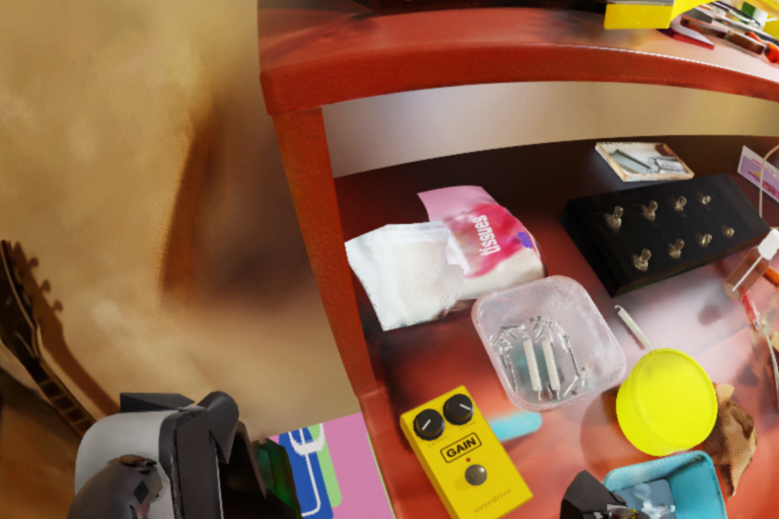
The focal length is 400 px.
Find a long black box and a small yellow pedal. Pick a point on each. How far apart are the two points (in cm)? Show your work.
Long black box: pixel (678, 228), depth ≈ 43.2 cm
Small yellow pedal: pixel (441, 423), depth ≈ 28.8 cm
Offset across the image ≈ 36.9 cm
Depth offset = 43.2 - 28.8 = 14.4 cm
Total distance = sqrt(offset across the image^2 + depth offset^2) = sqrt(36.9^2 + 14.4^2) = 39.6 cm
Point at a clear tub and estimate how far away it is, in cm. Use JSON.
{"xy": [554, 299], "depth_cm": 37.6}
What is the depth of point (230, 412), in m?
0.09
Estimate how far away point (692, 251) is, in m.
0.41
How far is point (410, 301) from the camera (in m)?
0.37
